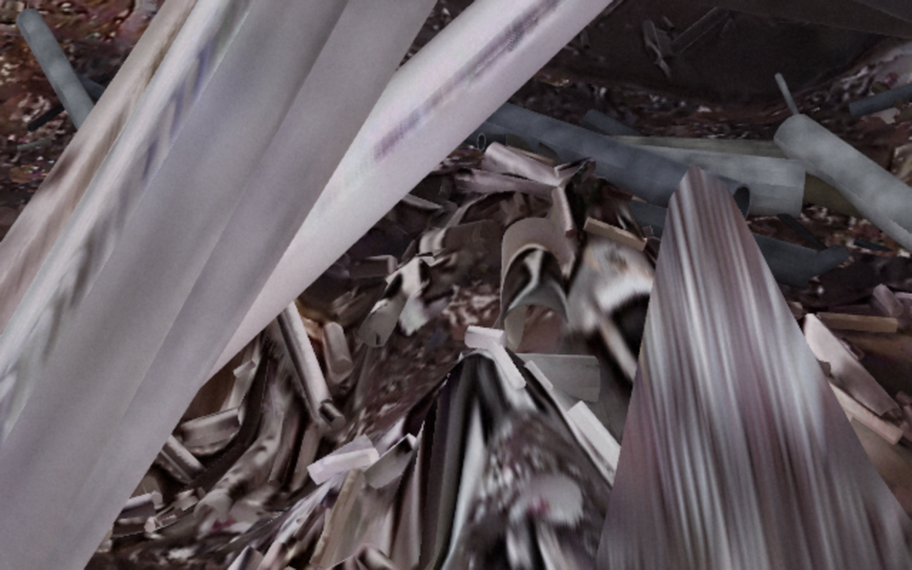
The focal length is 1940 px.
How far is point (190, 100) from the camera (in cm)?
103.7
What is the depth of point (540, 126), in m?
1.65
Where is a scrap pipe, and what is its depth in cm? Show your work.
Location: (536, 285)
Edges: (501, 285), (562, 278)
Size in pixels = sqrt((562 - 501)**2 + (285 - 278)**2) = 61 px
True size ~ 4.3 cm
Depth = focal length * true size / size in pixels = 1940 * 4.3 / 61 = 136.8 cm
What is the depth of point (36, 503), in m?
0.94
